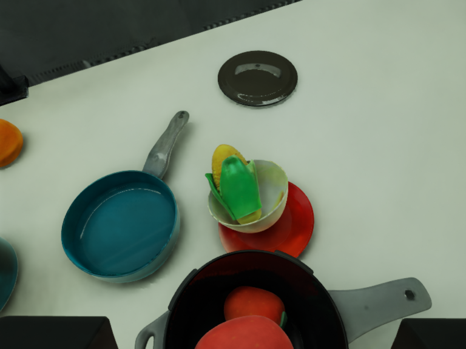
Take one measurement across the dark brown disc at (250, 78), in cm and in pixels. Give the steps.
Actual span ≈ 11.2 cm
Endpoints: (217, 78), (297, 78)
Span in pixels = 297 - 217 = 80 px
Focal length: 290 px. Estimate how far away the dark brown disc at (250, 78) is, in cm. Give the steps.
Depth = focal length × actual span / span in pixels = 290 × 11.2 / 80 = 40.6 cm
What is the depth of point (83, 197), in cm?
31.3
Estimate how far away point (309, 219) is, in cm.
29.4
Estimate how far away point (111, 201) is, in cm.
33.0
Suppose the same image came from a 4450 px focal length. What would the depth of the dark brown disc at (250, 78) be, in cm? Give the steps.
Depth = focal length × actual span / span in pixels = 4450 × 11.2 / 80 = 623.0 cm
